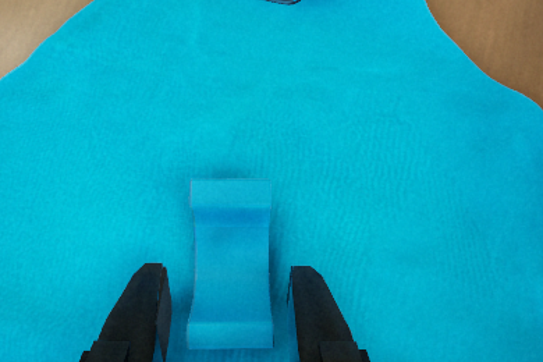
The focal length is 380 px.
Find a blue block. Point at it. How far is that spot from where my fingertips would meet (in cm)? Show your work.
Where the fingertips would meet: at (229, 284), depth ~ 15.1 cm
Blue block: at (219, 209), depth ~ 14.2 cm
Forward = object depth - fingertip depth = 14.2 - 15.1 = -0.9 cm
Right of the fingertips ~ -0.3 cm
Down from the fingertips ~ -3.0 cm
Distance = sqrt(forward**2 + right**2 + down**2) = sqrt((-0.9)**2 + (-0.3)**2 + (-3.0)**2) = 3.1 cm
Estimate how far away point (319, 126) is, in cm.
17.1
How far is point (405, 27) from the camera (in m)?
0.18
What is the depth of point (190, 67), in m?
0.18
